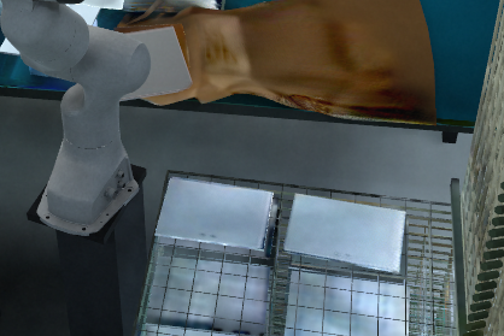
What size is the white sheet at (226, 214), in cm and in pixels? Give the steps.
Real span ≈ 23.2 cm
Edges: (163, 205), (268, 221)
Apparent span = √((268 − 163)² + (221 − 205)²) = 106 px
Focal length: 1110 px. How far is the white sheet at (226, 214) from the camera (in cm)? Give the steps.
Depth = focal length × real span / apparent span = 1110 × 23.2 / 106 = 242.9 cm
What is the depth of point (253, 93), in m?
2.40
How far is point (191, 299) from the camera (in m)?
2.27
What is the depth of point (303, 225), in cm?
236.9
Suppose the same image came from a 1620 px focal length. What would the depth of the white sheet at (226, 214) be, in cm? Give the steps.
Depth = focal length × real span / apparent span = 1620 × 23.2 / 106 = 354.6 cm
